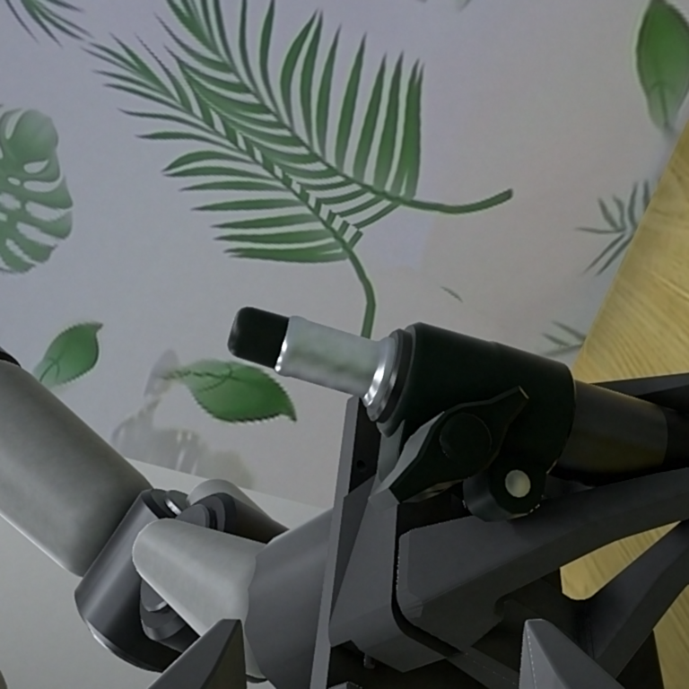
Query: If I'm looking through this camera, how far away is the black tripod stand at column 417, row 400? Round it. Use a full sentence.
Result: The distance between the lens and the black tripod stand at column 417, row 400 is 6 inches.
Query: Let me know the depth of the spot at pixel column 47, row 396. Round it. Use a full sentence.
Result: The picture puts the spot at pixel column 47, row 396 at a depth of 16 inches.
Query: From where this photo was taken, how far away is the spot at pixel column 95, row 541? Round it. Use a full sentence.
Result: The spot at pixel column 95, row 541 is at a depth of 14 inches.
